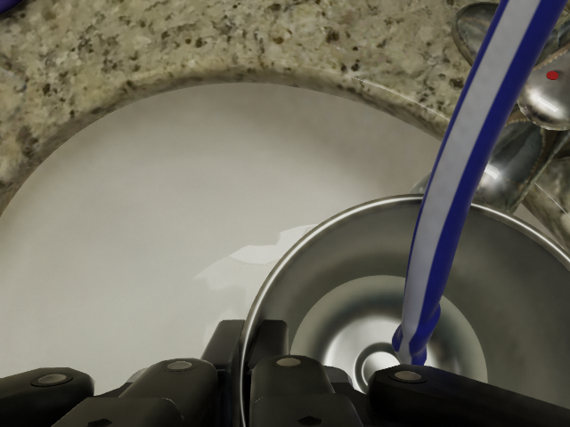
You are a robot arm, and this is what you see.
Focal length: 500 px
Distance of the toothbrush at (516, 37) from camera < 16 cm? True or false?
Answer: true
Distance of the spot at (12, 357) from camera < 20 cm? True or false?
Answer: false
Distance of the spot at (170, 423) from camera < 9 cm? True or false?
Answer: true
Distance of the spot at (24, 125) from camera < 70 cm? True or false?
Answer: true
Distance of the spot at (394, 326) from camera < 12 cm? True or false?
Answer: false
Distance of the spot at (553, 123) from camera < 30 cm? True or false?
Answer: true
